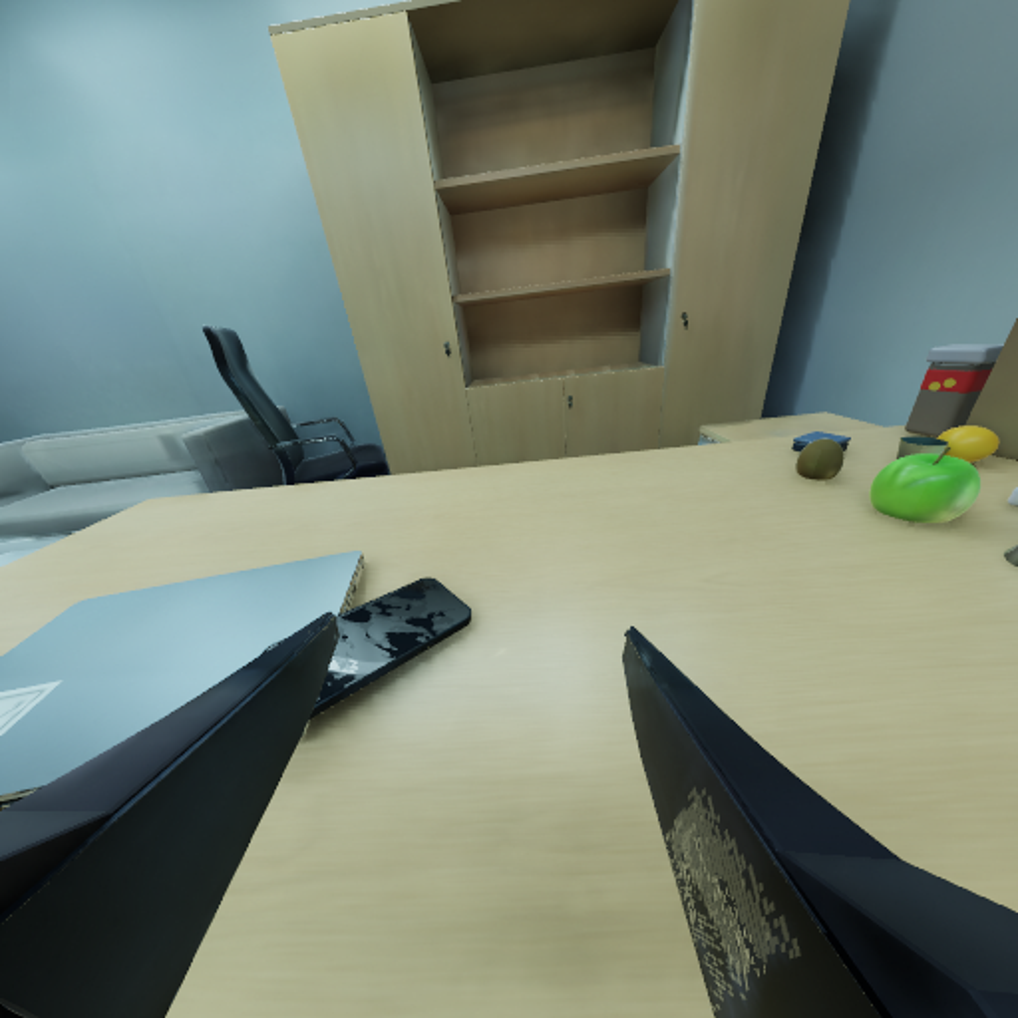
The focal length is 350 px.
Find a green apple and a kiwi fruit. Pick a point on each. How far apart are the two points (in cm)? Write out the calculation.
Green apple: at (905, 488), depth: about 39.5 cm
Kiwi fruit: at (824, 460), depth: about 50.3 cm
Offset across the image: about 4.7 cm
Depth offset = 50.3 - 39.5 = 10.8 cm
Straight-line distance = sqrt(offset across the image^2 + depth offset^2) = sqrt(4.7^2 + 10.8^2) = 11.8 cm
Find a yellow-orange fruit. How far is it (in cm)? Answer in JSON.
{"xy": [959, 438], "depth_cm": 50.7}
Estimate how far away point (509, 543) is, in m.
0.455
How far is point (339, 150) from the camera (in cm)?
133.9
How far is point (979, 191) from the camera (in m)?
1.008
